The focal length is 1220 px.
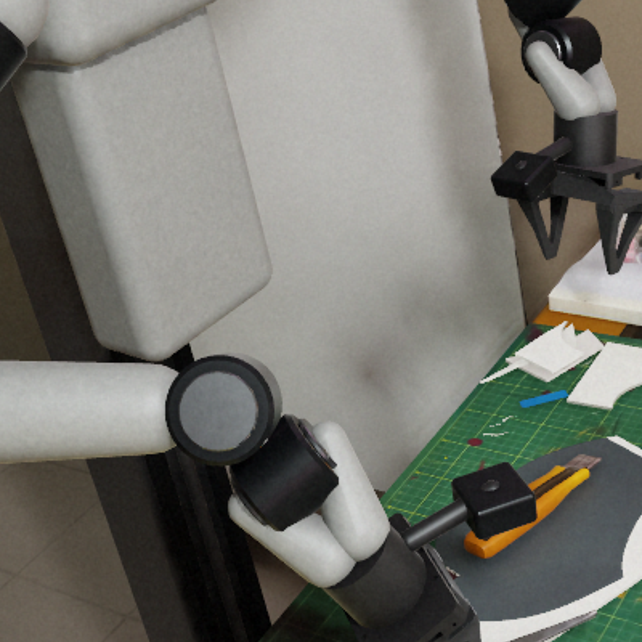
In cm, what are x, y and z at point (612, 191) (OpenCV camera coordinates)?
(25.4, -11.3, 105.7)

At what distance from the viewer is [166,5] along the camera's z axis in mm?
953

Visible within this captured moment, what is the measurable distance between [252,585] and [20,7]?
0.804m

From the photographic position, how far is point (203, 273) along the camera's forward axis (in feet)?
3.543

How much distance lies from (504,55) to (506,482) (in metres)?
1.002

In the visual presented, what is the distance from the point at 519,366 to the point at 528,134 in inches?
23.62

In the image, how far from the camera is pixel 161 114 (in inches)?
39.72

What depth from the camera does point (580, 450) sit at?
3.494 ft

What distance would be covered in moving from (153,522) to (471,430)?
0.364m

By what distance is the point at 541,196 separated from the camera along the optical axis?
1.134 metres

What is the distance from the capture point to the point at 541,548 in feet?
3.183

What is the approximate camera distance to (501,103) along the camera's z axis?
1.699 meters

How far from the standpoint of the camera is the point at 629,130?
5.286 feet

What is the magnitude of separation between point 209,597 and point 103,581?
0.951 m

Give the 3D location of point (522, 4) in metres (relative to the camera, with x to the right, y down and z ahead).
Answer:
(0.180, -0.283, 1.072)

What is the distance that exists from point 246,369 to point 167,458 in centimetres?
58.5

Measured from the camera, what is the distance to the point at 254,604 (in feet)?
4.590

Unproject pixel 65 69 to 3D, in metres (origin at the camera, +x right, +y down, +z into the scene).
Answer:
(-0.199, -0.195, 0.940)
